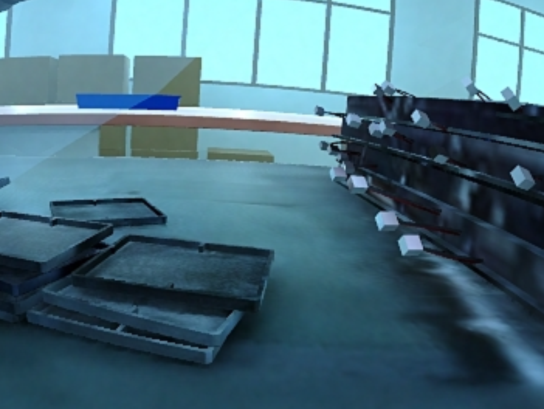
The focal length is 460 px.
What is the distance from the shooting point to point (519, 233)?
10.1cm

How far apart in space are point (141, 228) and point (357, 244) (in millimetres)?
59

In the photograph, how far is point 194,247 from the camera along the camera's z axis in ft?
0.30

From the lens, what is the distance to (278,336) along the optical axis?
2.76 inches

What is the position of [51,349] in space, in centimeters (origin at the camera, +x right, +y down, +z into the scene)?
(-3.1, 2.0, 5.9)

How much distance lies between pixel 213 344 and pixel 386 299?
0.136ft

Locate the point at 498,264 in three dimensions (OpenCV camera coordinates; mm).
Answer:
(55, 14, 102)

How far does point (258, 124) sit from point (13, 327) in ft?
3.38

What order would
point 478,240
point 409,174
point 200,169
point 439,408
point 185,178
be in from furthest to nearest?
point 200,169, point 185,178, point 409,174, point 478,240, point 439,408

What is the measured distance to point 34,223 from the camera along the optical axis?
9.2 centimetres

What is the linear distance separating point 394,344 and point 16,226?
0.08 metres

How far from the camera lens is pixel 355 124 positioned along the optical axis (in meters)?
0.17

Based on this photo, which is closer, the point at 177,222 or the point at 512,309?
the point at 512,309

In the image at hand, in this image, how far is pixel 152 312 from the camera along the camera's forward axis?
0.07m

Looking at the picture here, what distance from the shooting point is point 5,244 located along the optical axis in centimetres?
7.8

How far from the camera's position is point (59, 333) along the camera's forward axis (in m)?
0.06

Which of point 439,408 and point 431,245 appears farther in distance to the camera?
point 431,245
